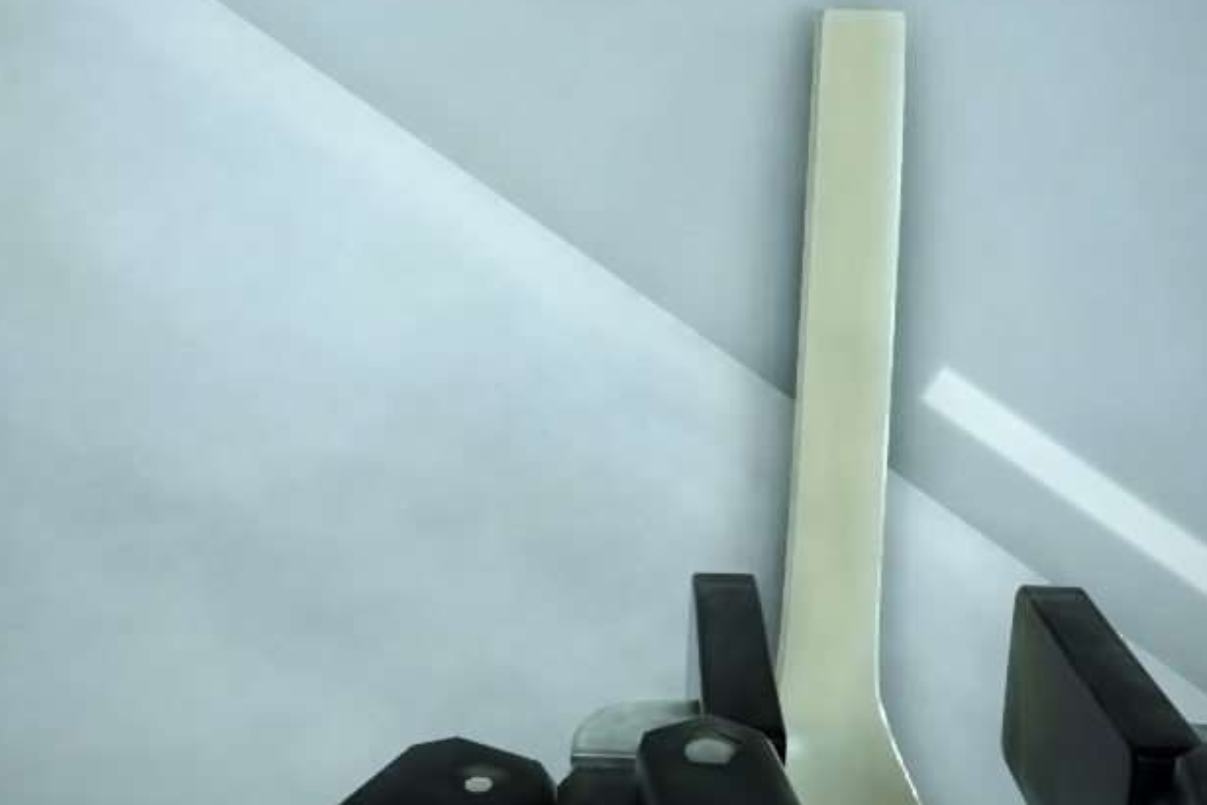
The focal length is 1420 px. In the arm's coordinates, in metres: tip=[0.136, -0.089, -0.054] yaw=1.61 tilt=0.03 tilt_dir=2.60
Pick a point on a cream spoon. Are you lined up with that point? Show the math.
Cream spoon: at (829, 776)
Spot straight below the gripper: (832, 558)
Offset right in the image ≈ 0.003 m
Offset up in the image ≈ -0.033 m
Image right, in the arm's axes = (cos(yaw), sin(yaw)) = (cos(1.61), sin(1.61)) = (-0.039, 0.999)
Image up, in the arm's axes = (-sin(yaw), cos(yaw)) = (-0.999, -0.039)
Move = offset right × image right + offset up × image up = 0.003 × (-0.039, 0.999) + (-0.033) × (-0.999, -0.039) = (0.033, 0.004) m
New position = tip + move = (0.136, -0.089) + (0.033, 0.004) = (0.169, -0.085) m
Distance to move = √(0.033² + 0.004²) = 0.033 m
Lined up (within 0.02 m)? 0.033 ≥ 0.02, so no
